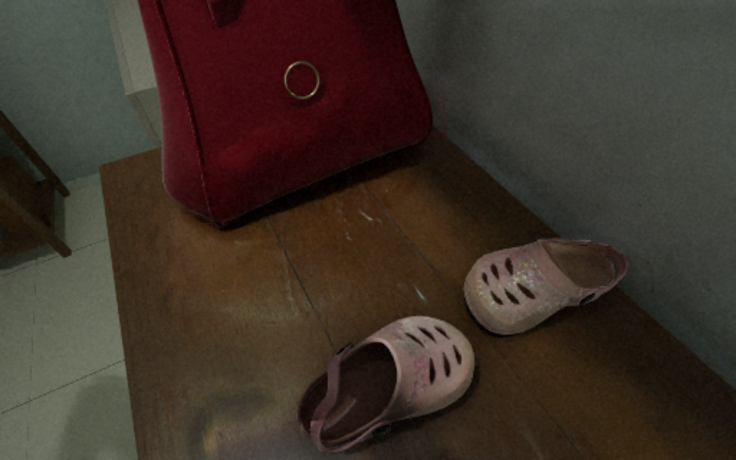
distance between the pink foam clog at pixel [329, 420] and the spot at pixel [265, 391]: 6.8 centimeters
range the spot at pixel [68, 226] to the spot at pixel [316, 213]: 173.4 centimeters
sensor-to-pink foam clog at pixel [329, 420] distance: 30.7 centimeters
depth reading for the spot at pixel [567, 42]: 38.0 centimeters
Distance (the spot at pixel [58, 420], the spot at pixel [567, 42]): 157.8 centimeters
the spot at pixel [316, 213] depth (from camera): 47.6 centimeters
